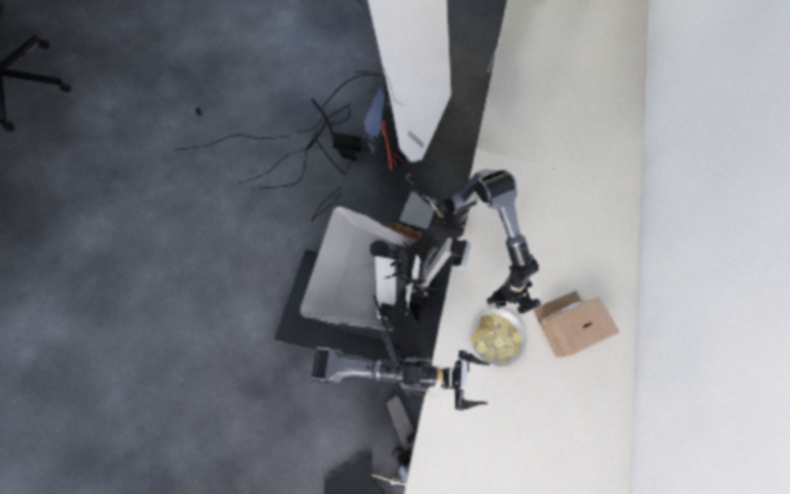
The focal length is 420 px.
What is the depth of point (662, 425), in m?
1.28
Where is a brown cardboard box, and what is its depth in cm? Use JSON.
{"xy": [565, 338], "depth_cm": 138.3}
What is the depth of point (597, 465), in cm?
136.2
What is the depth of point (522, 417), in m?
1.39
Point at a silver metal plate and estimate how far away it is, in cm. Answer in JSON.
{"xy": [513, 321], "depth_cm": 149.0}
